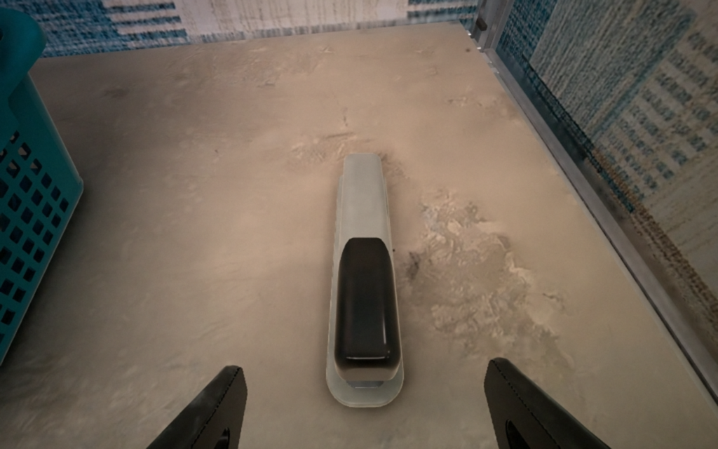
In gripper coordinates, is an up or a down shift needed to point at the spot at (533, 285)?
Down
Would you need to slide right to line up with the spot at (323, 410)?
No
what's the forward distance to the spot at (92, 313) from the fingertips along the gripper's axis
~89 millimetres
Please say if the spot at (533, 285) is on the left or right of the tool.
Right
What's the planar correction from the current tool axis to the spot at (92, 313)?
Left 160 millimetres; down 58 millimetres
